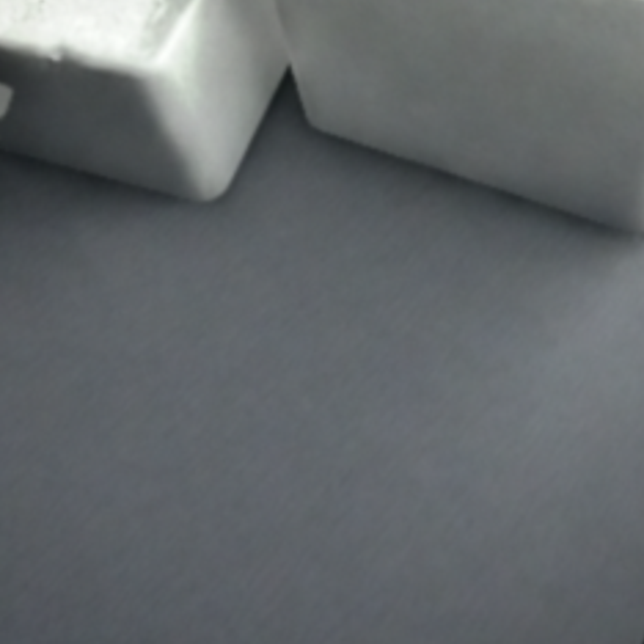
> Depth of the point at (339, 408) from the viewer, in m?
approx. 0.312 meters
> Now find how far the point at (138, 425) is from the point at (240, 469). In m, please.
approx. 0.041 meters
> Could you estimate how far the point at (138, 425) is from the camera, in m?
approx. 0.321 meters
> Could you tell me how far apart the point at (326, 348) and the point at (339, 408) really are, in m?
approx. 0.023 meters
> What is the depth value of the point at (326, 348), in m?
approx. 0.321 meters
